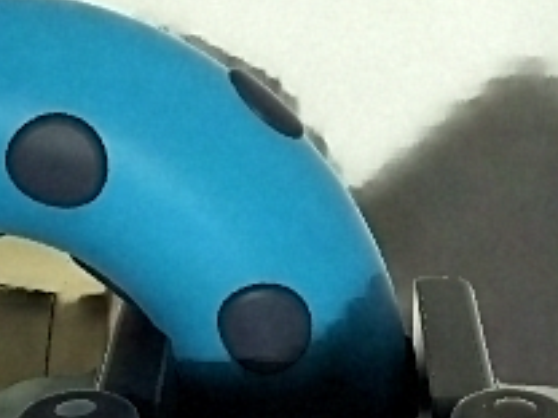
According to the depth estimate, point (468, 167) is thirty centimetres from the camera.
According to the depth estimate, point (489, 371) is seventeen centimetres from the camera.
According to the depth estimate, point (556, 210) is thirty centimetres from the camera.
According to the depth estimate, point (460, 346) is seventeen centimetres from the camera.
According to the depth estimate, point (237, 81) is seventeen centimetres from the camera.
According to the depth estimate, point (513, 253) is thirty centimetres from the camera.
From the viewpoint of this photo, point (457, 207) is thirty centimetres away.
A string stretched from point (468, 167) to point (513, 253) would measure two centimetres.
